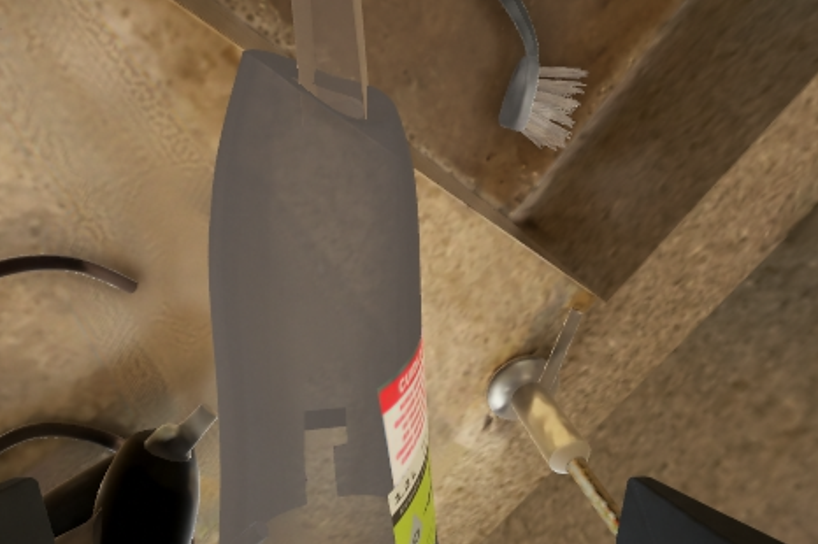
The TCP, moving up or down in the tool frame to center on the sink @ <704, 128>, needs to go 1.7 inches up.
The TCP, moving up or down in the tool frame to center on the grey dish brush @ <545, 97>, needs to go 2.4 inches up.
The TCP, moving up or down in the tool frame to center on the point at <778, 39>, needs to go 3.6 inches up.
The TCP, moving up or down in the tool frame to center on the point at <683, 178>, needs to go 0.7 inches up.
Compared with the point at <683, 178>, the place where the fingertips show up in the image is lower.
